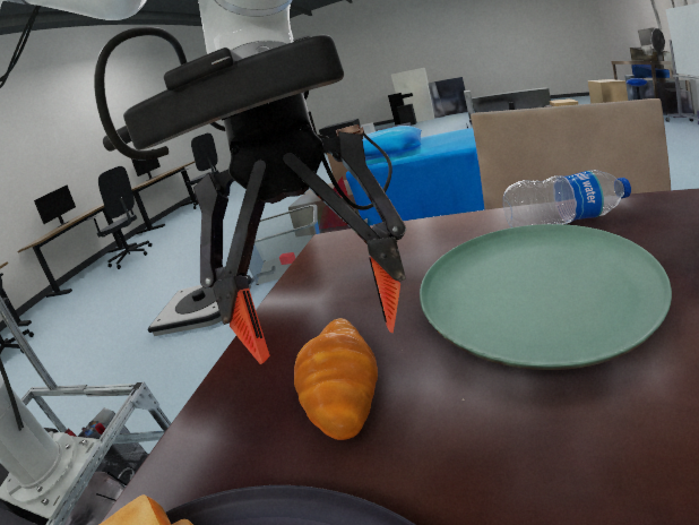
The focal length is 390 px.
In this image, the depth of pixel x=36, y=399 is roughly 83.0 cm.
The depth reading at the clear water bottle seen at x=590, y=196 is 45.5 cm.
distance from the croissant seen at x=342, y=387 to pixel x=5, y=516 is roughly 82.4 cm
